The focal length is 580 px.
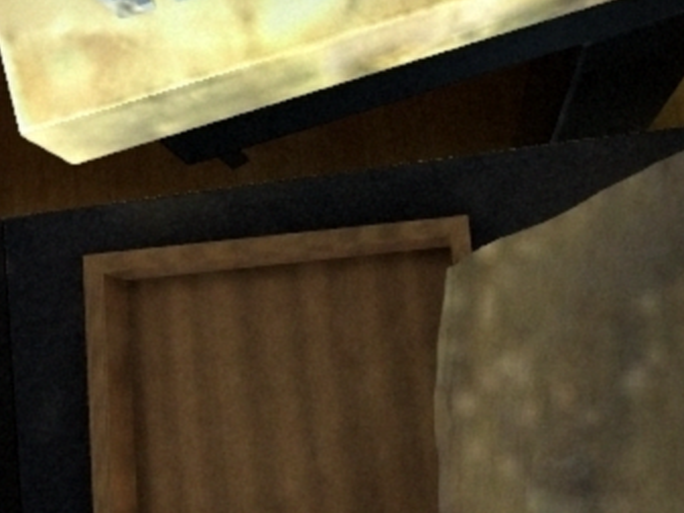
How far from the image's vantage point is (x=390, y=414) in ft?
0.801

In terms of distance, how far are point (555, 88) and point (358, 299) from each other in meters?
0.228

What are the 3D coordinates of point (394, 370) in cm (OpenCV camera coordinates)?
(2.4, 5.0, 24.8)

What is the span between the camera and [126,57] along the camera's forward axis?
0.854 ft

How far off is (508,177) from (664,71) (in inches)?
7.51

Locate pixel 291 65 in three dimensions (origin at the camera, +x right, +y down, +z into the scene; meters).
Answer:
(-0.017, -0.075, 0.255)

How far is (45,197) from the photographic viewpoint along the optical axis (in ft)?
3.863

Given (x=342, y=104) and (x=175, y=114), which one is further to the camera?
(x=342, y=104)

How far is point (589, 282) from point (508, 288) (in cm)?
4.0

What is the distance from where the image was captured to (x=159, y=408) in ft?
0.869

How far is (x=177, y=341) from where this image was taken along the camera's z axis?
0.270 m

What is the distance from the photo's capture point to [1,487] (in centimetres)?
27.9

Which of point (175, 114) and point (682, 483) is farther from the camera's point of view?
point (175, 114)

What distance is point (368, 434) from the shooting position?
0.801 ft

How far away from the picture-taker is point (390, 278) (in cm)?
25.8

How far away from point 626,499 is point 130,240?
0.891ft

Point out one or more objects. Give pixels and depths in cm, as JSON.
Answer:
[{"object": "brown paper sheet", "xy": [559, 402], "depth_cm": 6.5}]
